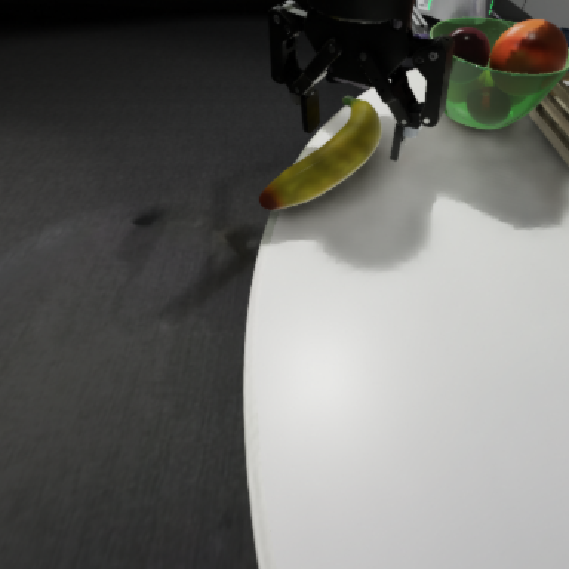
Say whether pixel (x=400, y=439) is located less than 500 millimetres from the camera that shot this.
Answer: yes
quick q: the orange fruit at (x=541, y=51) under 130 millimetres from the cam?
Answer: no
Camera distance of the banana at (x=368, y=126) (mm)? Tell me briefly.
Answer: The distance between the lens and the banana at (x=368, y=126) is 283 millimetres.
